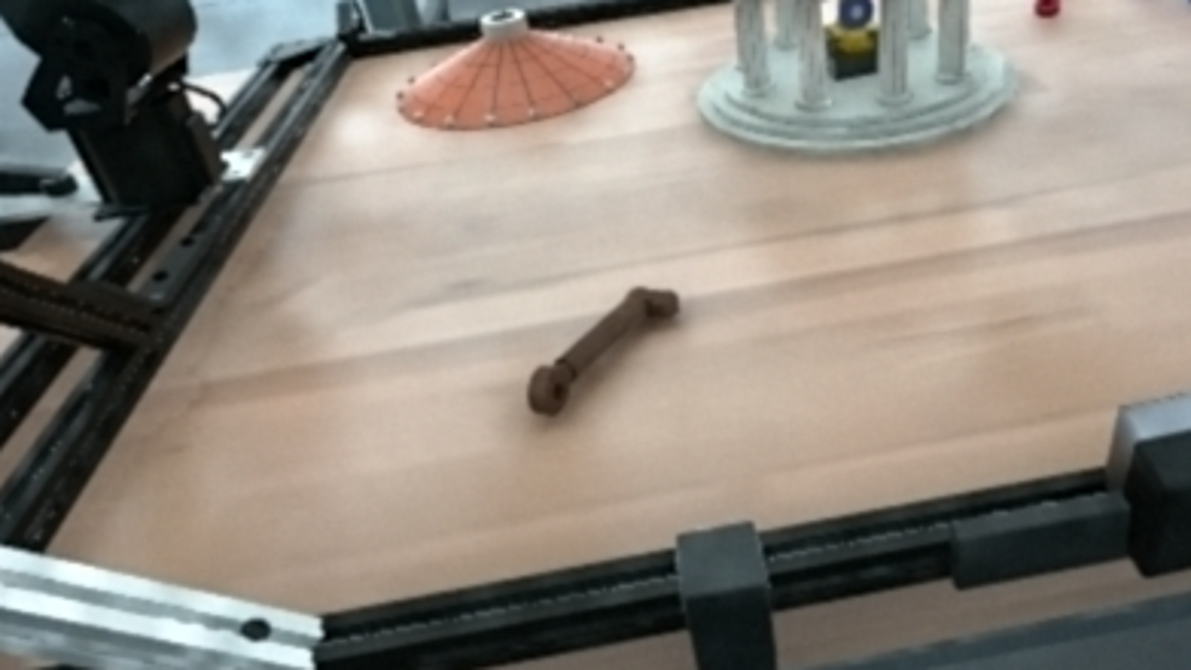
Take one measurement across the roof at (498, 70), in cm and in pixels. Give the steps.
True size ≈ 19.6 cm
Edge pixels: (405, 89), (624, 45)
Apparent size = sqrt((624 - 405)^2 + (89 - 45)^2) = 223 px
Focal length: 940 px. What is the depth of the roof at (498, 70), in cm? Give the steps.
Depth = focal length * true size / apparent size = 940 * 19.6 / 223 = 82.6 cm
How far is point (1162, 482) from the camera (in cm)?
28.1
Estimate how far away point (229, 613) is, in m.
0.296
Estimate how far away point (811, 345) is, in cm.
44.2
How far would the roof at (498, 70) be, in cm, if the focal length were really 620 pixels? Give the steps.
Depth = focal length * true size / apparent size = 620 * 19.6 / 223 = 54.5 cm
